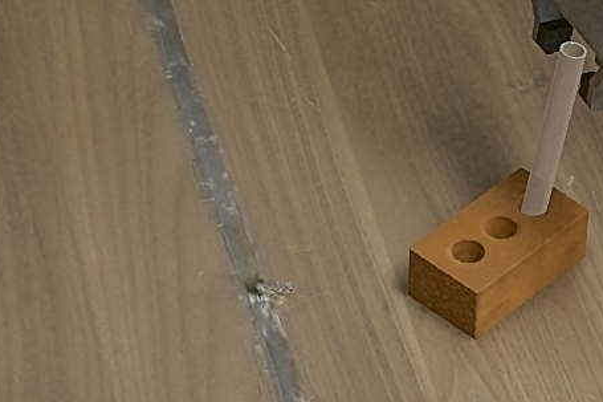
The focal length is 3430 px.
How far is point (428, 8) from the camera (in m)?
2.200
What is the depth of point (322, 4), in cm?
219.8
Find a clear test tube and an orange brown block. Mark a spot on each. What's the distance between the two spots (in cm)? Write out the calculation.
Clear test tube: pixel (533, 206), depth ≈ 200.5 cm
Orange brown block: pixel (445, 263), depth ≈ 197.1 cm
Difference in the image plane ≈ 6.1 cm
Depth difference = 200.5 - 197.1 = 3.4 cm
Total distance = √(difference in the image plane² + depth difference²) = √(6.1² + 3.4²) = 7.0 cm
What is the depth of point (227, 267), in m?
2.017
